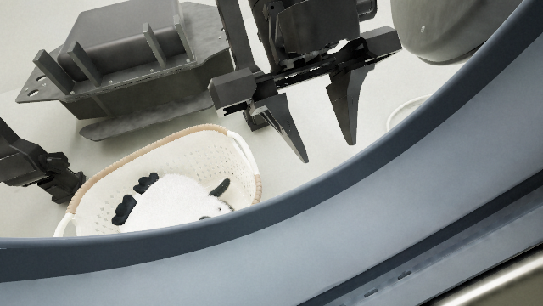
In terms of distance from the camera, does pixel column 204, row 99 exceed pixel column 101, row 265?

yes

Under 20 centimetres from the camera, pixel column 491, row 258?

yes

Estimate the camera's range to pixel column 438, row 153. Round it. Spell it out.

fourteen centimetres

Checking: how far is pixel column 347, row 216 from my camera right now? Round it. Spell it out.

fifteen centimetres

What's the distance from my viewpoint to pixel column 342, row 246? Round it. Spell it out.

fifteen centimetres

